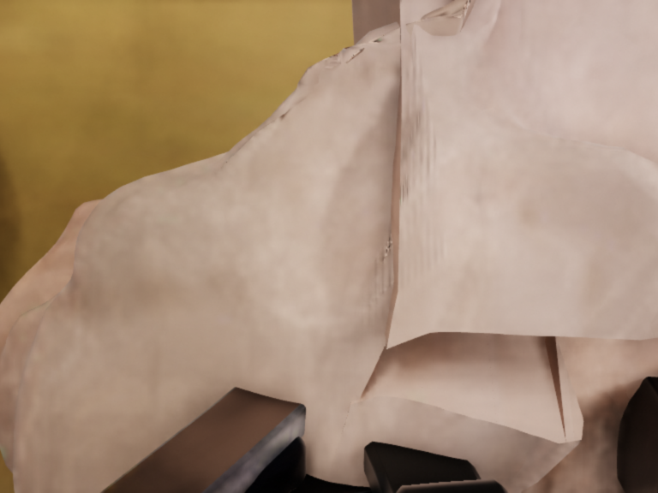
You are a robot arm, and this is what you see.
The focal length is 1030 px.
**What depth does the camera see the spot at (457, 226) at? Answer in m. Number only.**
0.113

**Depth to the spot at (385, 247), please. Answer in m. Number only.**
0.123

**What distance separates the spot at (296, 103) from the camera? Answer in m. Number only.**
0.123

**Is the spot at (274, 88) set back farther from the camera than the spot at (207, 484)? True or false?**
true

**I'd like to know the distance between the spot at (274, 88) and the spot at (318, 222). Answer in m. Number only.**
0.177

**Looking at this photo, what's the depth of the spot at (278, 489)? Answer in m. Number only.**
0.119

